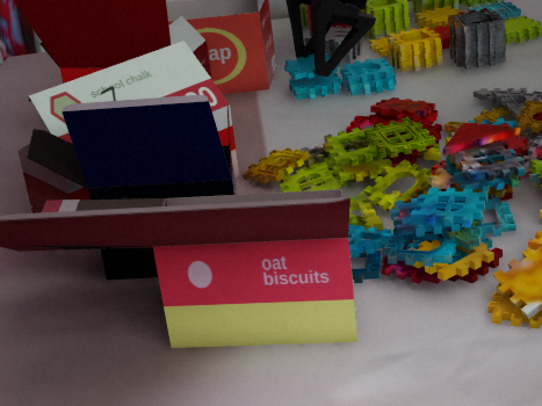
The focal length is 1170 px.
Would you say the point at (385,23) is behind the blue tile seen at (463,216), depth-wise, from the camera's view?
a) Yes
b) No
a)

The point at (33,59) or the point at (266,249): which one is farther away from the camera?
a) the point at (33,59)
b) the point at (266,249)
a)

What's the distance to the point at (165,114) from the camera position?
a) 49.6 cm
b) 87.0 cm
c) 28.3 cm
b)

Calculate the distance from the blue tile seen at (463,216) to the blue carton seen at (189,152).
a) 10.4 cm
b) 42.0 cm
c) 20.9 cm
c)

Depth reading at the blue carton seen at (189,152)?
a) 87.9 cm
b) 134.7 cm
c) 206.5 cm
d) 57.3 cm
a)

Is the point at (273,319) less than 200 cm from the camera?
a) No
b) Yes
b)

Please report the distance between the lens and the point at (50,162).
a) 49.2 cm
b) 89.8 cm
b)

